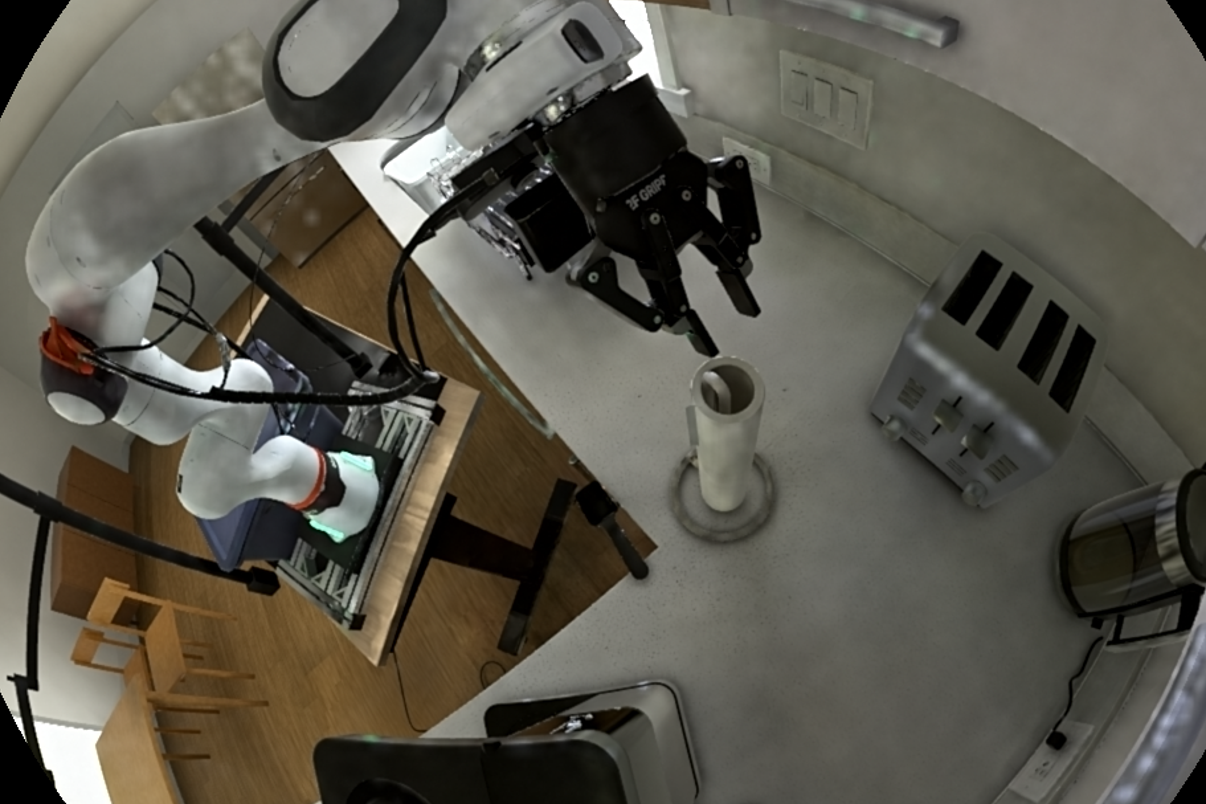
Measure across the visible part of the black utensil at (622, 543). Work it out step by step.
True size ≈ 15.3 cm
Opposite edges: (584, 486), (645, 578)
Apparent size = √((645 − 584)² + (578 − 486)²) = 110 px
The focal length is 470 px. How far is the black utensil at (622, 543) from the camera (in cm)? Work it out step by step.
Distance from the camera = focal length × true size / apparent size = 470 × 15.3 / 110 = 65.4 cm
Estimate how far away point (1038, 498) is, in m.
0.483
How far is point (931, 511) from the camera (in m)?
0.530
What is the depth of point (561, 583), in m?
1.516
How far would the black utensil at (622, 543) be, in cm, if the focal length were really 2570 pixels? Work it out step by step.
Distance from the camera = focal length × true size / apparent size = 2570 × 15.3 / 110 = 357.5 cm
